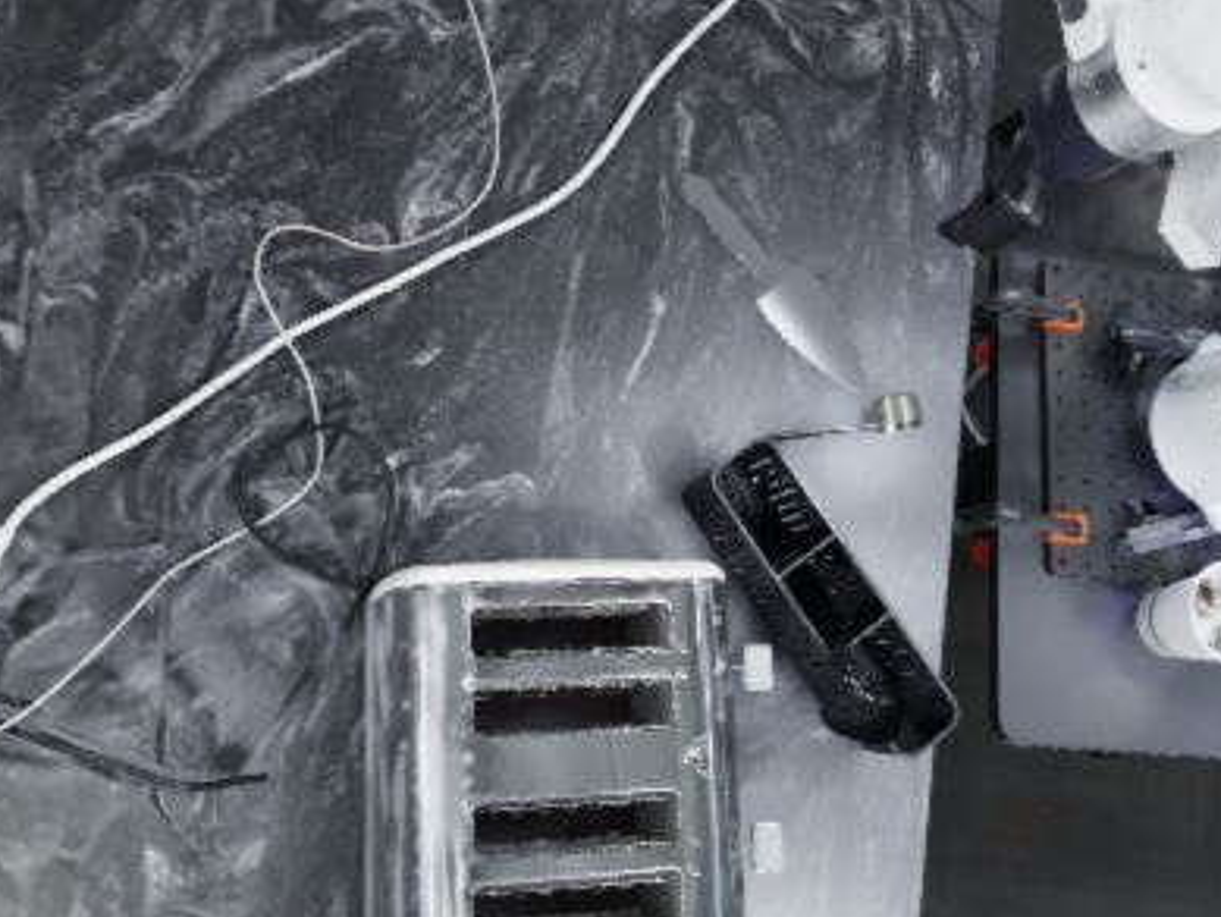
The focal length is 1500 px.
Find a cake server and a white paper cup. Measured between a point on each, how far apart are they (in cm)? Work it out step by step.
Cake server: pixel (792, 312), depth ≈ 128.8 cm
White paper cup: pixel (1162, 635), depth ≈ 135.2 cm
Offset in the image plane ≈ 44.6 cm
Depth offset = 135.2 - 128.8 = 6.4 cm
Straight-line distance = √(offset in the image plane² + depth offset²) = √(44.6² + 6.4²) = 45.1 cm
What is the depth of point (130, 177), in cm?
118.5
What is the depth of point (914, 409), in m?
1.259
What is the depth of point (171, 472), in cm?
113.4
